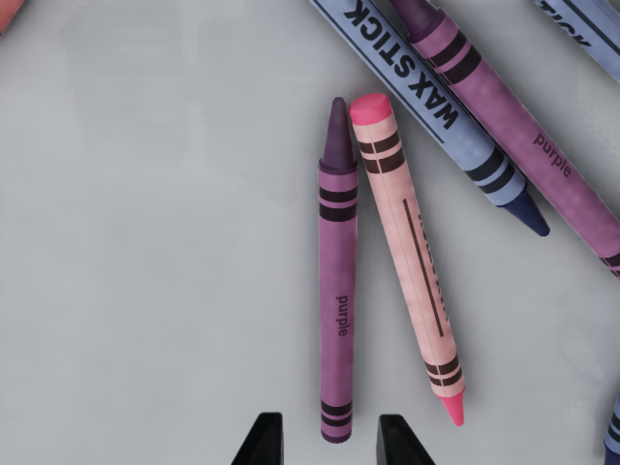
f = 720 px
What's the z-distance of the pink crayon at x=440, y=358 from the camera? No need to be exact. About 7 inches
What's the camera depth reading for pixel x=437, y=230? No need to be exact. About 6 inches
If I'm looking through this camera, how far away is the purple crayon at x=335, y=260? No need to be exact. About 6 inches
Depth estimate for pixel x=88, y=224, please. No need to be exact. About 6 inches
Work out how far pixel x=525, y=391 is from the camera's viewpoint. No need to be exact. About 7 inches
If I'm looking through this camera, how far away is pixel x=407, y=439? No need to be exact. About 5 inches
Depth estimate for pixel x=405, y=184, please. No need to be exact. About 6 inches
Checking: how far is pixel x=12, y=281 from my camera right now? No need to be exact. About 7 inches
